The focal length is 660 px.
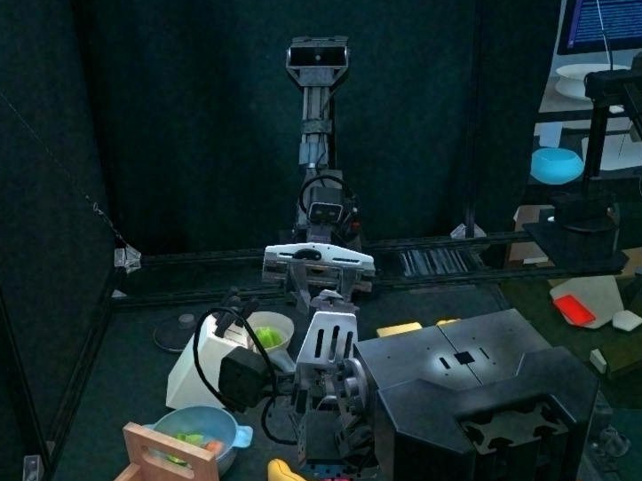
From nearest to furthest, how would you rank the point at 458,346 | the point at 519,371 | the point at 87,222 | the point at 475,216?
the point at 519,371 → the point at 458,346 → the point at 87,222 → the point at 475,216

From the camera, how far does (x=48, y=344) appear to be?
97.4 centimetres

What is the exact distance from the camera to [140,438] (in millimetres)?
771

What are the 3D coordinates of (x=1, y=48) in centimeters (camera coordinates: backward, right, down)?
(-87.7, -42.5, -25.5)

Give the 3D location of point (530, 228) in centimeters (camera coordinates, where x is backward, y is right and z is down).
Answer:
(-146.3, 46.3, -2.7)

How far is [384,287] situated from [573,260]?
15.10 inches

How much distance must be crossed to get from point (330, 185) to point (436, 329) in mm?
699

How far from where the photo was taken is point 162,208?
4.580ft

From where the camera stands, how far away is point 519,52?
4.539 ft

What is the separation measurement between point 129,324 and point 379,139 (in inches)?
24.53

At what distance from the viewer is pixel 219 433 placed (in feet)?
3.041

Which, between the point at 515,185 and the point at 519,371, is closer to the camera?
the point at 519,371

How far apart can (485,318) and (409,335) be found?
4.1cm

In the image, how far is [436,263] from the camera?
1392mm

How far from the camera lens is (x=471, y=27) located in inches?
51.15

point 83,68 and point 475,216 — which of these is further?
point 475,216

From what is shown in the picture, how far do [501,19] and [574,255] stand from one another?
0.489 metres

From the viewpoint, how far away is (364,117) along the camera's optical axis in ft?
4.529

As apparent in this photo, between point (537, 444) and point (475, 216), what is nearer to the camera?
point (537, 444)

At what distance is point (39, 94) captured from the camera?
1.011 metres

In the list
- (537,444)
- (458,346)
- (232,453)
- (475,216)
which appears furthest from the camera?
(475,216)

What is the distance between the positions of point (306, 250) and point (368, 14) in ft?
1.962

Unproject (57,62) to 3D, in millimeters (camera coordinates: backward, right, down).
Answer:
(-1107, -442, -298)
